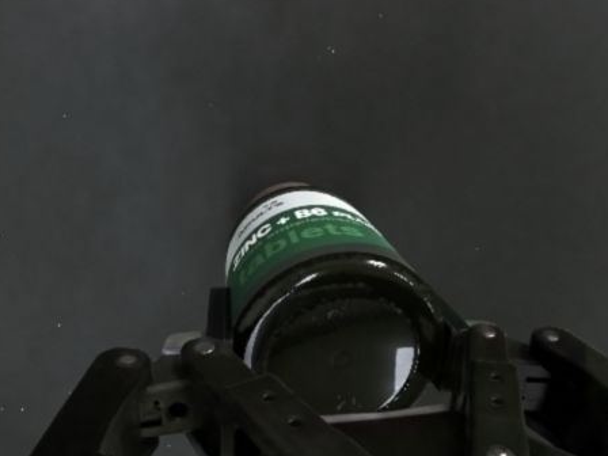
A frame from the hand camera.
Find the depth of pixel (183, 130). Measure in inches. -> 8.7 in.
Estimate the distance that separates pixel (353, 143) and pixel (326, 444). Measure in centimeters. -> Best guess: 17.7 cm.
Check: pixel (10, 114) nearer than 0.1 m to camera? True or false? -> False.
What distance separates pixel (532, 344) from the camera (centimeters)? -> Looks like 12.6 cm.
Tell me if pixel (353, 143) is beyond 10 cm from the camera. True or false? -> True.
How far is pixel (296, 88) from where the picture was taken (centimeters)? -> Depth: 22.4 cm.
